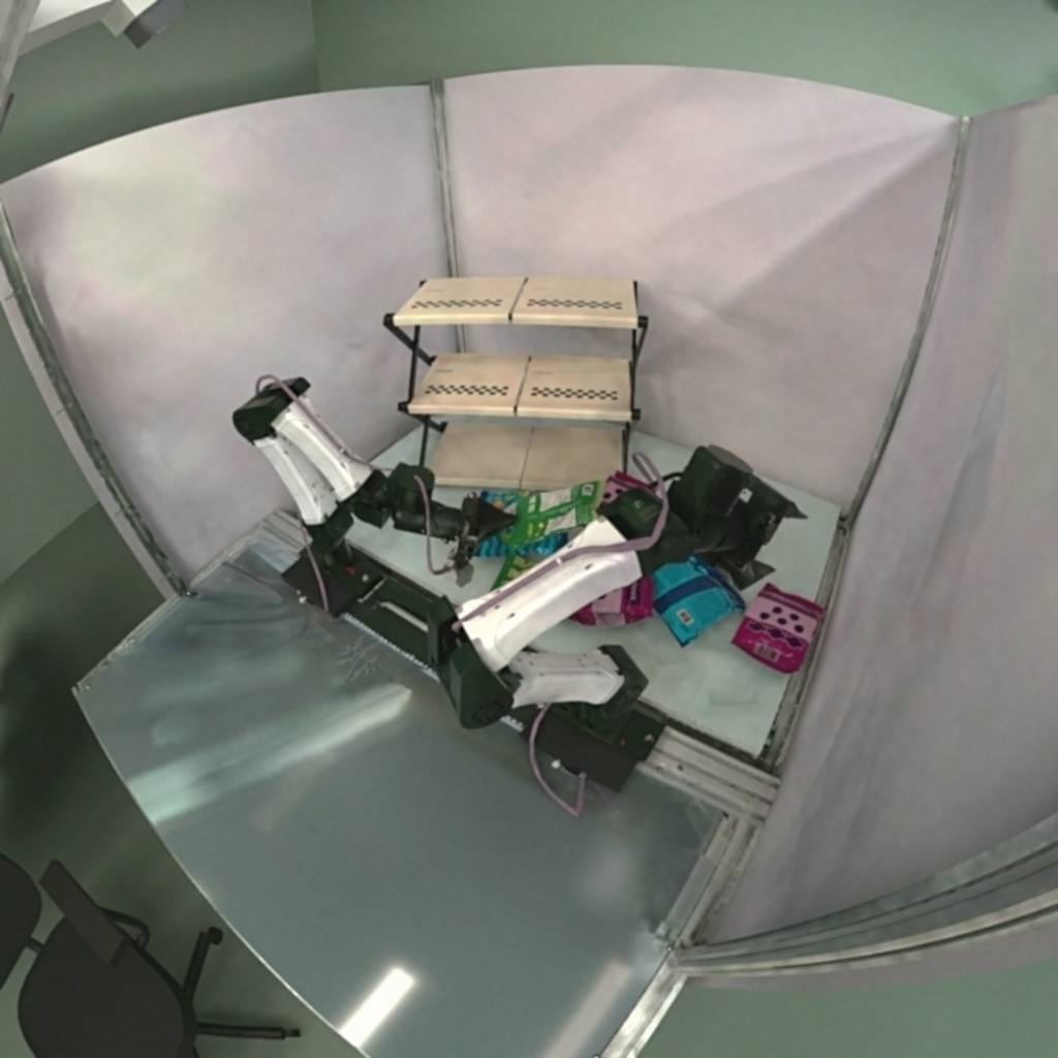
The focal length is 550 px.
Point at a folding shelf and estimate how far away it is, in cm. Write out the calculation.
Position in the image: (549, 464)
Edges: (515, 276), (515, 487)
Size in pixels = 487 - 276 = 211 px
Actual size ≈ 47.7 cm
Distance = focal length × actual size / size in pixels = 550 × 47.7 / 211 = 124.3 cm
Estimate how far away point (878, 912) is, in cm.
18.0
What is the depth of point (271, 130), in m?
0.832
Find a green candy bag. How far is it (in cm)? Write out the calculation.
Position in the image: (543, 520)
Edges: (514, 524), (603, 493)
Size in pixels = √((603 - 514)² + (524 - 493)²) = 94 px
Actual size ≈ 16.4 cm
Distance = focal length × actual size / size in pixels = 550 × 16.4 / 94 = 96.0 cm
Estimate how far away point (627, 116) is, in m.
0.922
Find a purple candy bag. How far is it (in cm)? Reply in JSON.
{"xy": [781, 624], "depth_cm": 88.1}
